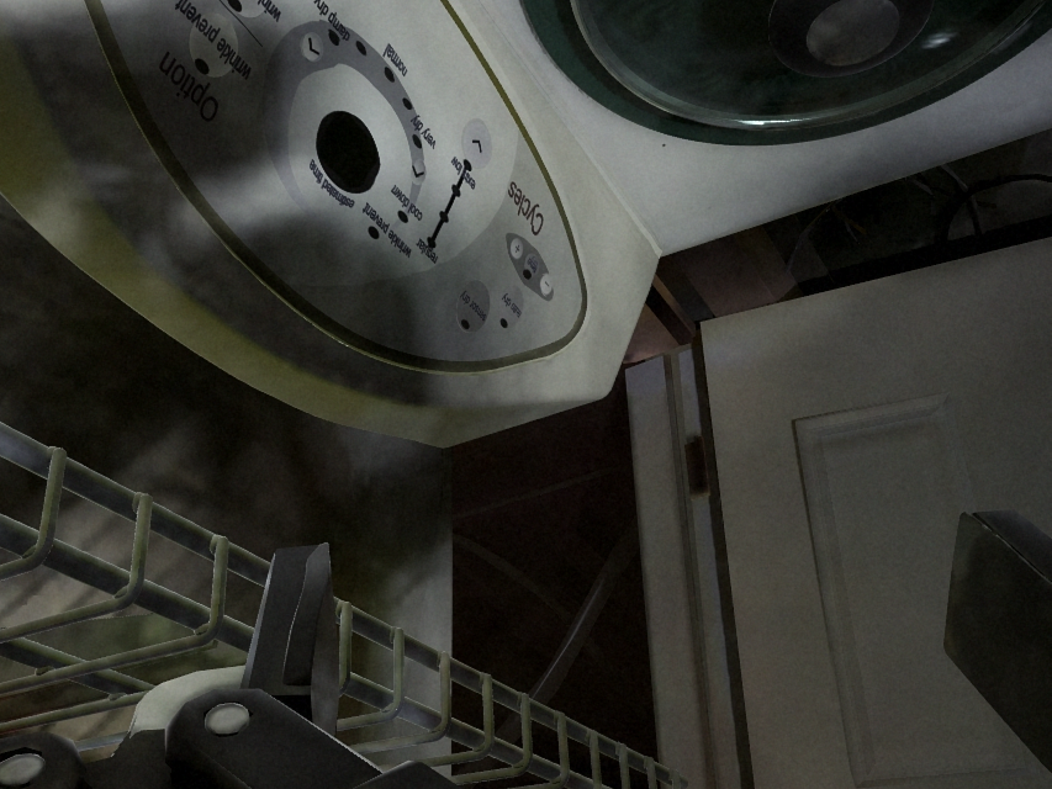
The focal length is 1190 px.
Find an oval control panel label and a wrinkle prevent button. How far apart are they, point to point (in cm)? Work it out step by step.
Oval control panel label: pixel (468, 302), depth ~ 50.5 cm
Wrinkle prevent button: pixel (215, 46), depth ~ 38.1 cm
Gap across the image ~ 10.8 cm
Depth gap = 50.5 - 38.1 = 12.4 cm
Straight-line distance = sqrt(gap across the image**2 + depth gap**2) = sqrt(10.8**2 + 12.4**2) = 16.4 cm
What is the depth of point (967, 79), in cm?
52.3
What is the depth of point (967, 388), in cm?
167.5
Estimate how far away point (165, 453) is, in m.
0.764
